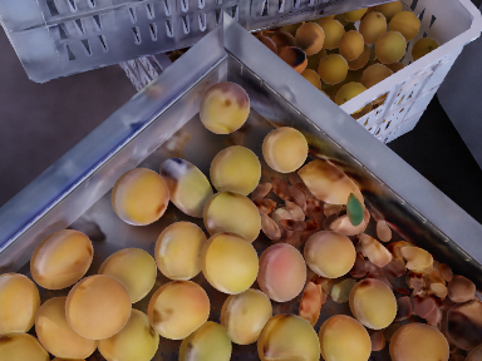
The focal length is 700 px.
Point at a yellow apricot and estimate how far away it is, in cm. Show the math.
Pixel: (221, 110)
Edge pixels: (224, 81), (224, 134)
Span in pixels = 134 - 81 = 53 px
Actual span ≈ 4.2 cm
Depth = focal length × actual span / span in pixels = 700 × 4.2 / 53 = 55.5 cm
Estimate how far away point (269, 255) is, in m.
0.518
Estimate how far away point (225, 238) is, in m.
0.501
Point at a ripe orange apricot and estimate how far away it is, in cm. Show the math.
Pixel: (102, 316)
Edge pixels: (65, 307), (131, 307)
Span in pixels = 131 - 65 = 66 px
Actual span ≈ 4.3 cm
Depth = focal length × actual span / span in pixels = 700 × 4.3 / 66 = 45.6 cm
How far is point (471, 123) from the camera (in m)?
0.947
